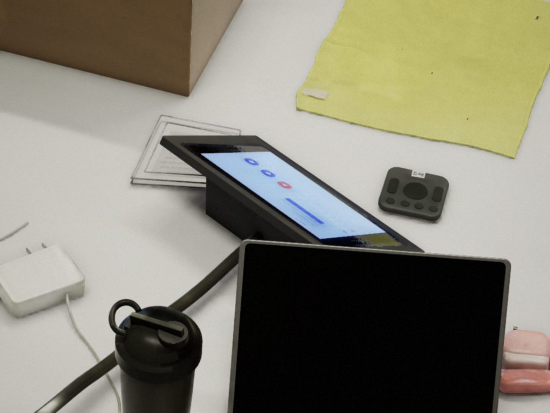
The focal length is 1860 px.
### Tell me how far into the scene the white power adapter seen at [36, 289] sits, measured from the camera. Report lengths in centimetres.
roughly 225 cm

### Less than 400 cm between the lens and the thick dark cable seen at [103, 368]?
yes

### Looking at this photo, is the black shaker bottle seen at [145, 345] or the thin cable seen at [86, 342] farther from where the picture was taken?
the thin cable

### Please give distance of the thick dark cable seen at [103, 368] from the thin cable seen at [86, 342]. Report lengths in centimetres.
roughly 9 cm

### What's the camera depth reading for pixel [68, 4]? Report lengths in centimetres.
roughly 252 cm

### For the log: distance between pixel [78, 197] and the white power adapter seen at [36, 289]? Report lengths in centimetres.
roughly 20 cm

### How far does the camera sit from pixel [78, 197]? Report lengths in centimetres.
roughly 241 cm

